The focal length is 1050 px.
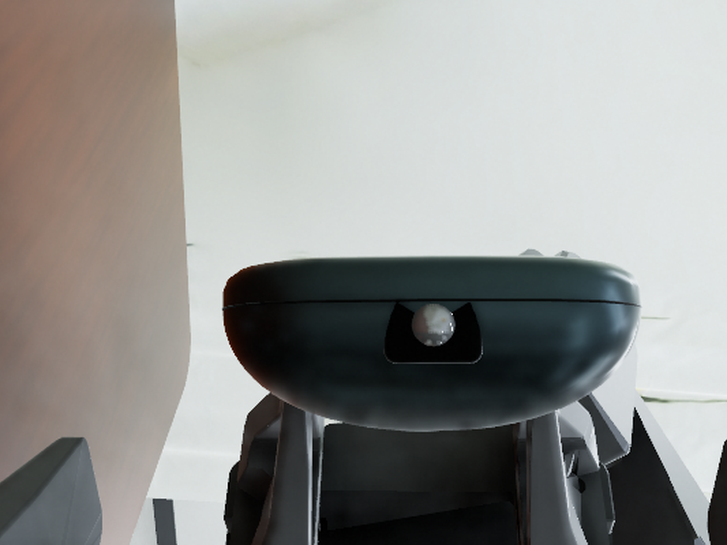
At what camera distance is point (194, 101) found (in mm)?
726

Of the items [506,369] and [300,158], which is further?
[300,158]

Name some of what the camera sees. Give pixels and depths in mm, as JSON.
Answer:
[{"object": "black remote control", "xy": [497, 371], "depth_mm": 98}]

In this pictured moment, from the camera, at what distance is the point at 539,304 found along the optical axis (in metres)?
0.096

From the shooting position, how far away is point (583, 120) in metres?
0.695

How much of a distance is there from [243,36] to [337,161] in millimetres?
108

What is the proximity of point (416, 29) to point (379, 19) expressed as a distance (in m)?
0.024

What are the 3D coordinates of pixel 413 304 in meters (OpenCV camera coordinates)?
(0.005, 0.003, 0.096)

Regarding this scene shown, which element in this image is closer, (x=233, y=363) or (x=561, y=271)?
(x=561, y=271)

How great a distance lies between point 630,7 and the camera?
25.42 inches

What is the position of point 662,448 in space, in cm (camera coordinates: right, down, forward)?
(18.0, 10.7, 62.6)

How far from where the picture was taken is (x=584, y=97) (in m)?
0.685

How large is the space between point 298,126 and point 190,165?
3.44 inches

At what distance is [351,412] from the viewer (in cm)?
10.3

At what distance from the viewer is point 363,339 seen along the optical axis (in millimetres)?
97

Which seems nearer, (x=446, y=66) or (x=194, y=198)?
(x=446, y=66)

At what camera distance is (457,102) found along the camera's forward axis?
0.699 m

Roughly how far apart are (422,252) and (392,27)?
0.175 meters
